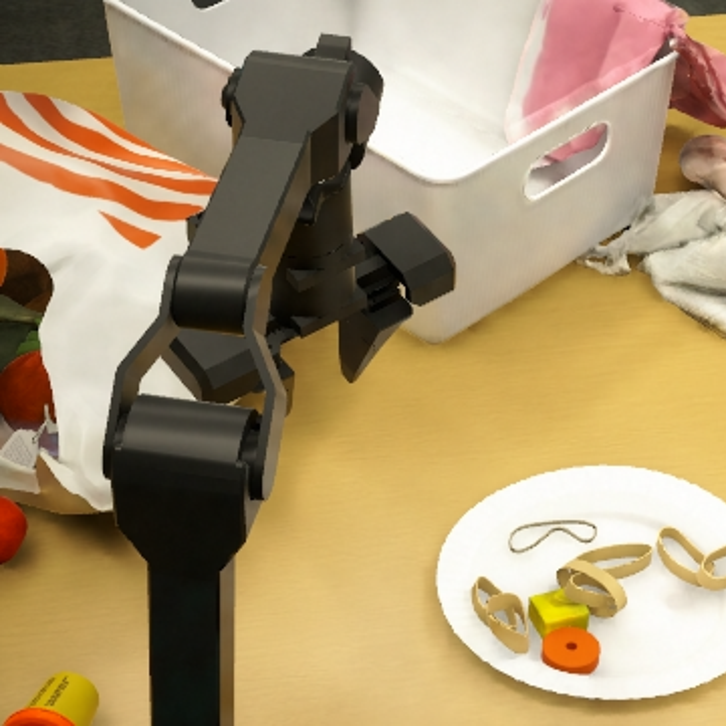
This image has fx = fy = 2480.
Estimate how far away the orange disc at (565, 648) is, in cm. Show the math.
Real span: about 3.7 cm
Edges: (542, 644), (598, 655)
Span in the image = sqrt((598 - 542)^2 + (655 - 644)^2) = 57 px
Depth = focal length * real span / span in the image = 2480 * 3.7 / 57 = 161.0 cm
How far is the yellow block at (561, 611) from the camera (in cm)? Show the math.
Real span: about 4.1 cm
Edges: (528, 618), (586, 607)
Span in the image = sqrt((586 - 528)^2 + (618 - 607)^2) = 59 px
Depth = focal length * real span / span in the image = 2480 * 4.1 / 59 = 172.3 cm
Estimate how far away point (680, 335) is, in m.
1.904
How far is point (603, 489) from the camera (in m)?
1.730
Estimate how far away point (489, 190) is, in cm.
180.6
